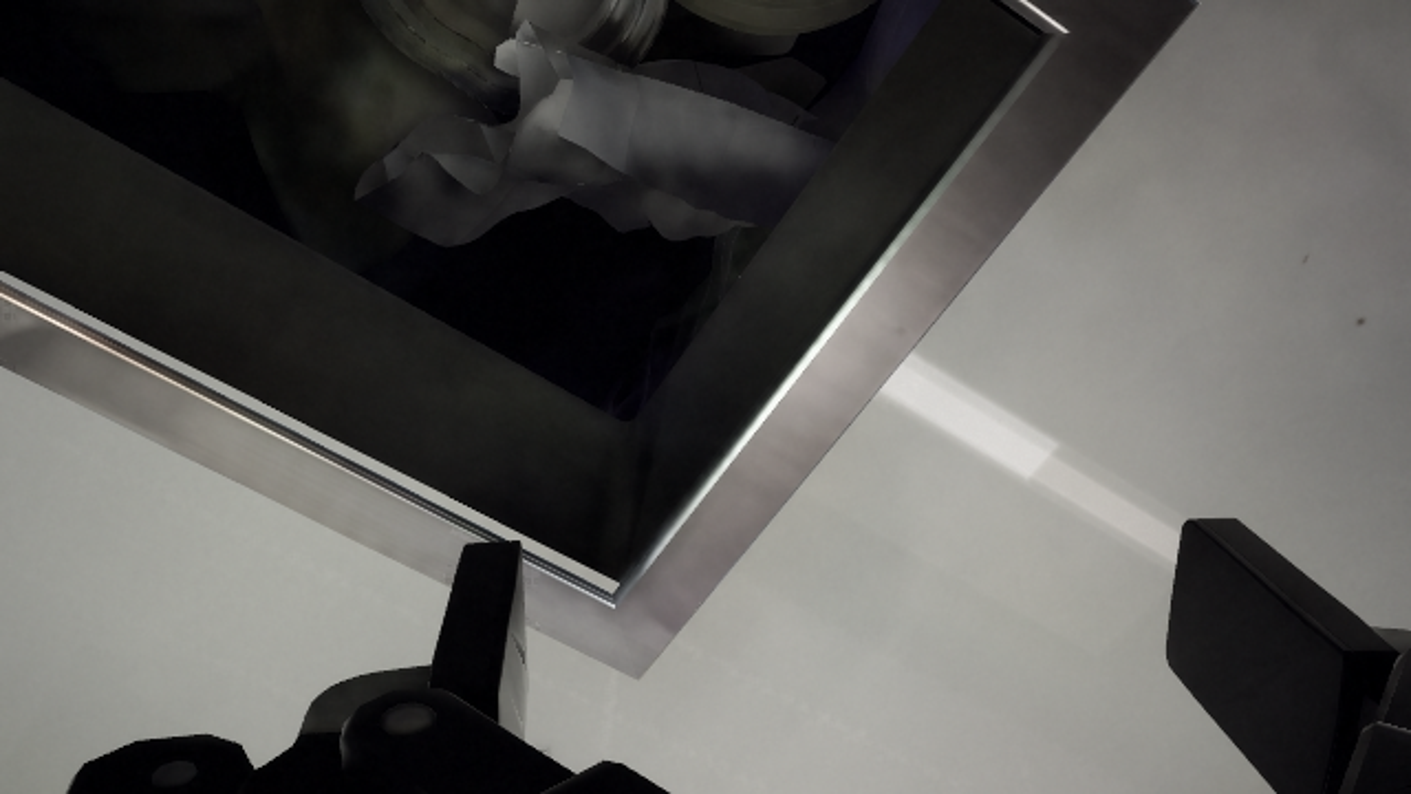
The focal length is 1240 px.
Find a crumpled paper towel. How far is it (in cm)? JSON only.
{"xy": [682, 120], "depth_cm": 40.9}
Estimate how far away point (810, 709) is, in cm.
30.2
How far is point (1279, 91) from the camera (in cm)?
22.7
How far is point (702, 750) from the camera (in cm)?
30.9
